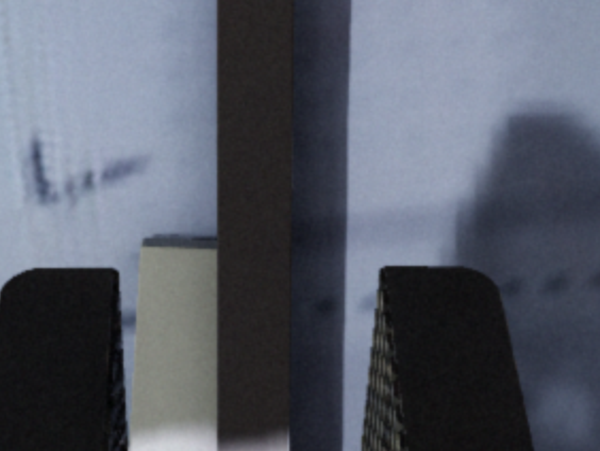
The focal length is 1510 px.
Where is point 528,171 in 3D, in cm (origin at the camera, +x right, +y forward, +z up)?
(2.5, 16.5, 0.6)

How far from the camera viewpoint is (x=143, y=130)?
0.162 m

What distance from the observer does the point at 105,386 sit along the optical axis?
0.092m

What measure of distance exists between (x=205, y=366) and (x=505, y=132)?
0.134 ft

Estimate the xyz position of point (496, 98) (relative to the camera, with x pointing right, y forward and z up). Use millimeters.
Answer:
(21, 163, 14)

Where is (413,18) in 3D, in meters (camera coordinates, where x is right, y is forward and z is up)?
(0.012, 0.161, 0.022)

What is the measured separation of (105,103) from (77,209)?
0.012m

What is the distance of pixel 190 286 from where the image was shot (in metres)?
0.160

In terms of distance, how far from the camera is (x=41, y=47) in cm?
15.9

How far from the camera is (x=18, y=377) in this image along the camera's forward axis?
9.2cm

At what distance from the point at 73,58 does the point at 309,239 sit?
32 mm

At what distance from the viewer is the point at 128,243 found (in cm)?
16.4

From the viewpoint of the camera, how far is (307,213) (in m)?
0.165

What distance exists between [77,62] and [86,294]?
0.066 m

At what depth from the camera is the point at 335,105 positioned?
16.2cm

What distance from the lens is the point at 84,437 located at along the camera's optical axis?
89mm

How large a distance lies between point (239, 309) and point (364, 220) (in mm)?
19
